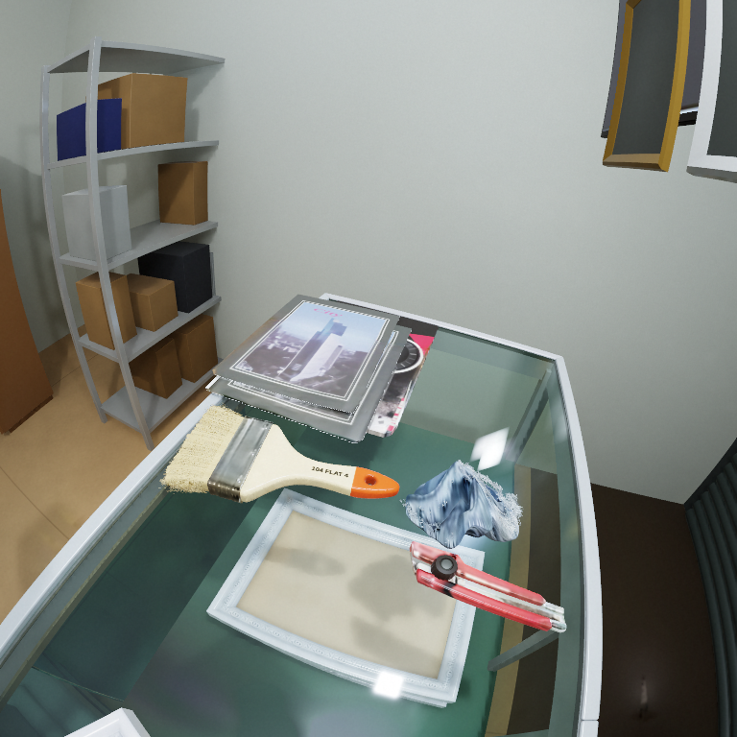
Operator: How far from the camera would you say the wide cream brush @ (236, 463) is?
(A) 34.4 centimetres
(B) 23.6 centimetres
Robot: A
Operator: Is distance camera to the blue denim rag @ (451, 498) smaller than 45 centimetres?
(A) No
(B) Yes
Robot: B
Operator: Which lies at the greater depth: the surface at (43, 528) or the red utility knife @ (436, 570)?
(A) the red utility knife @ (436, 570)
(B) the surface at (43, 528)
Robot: B
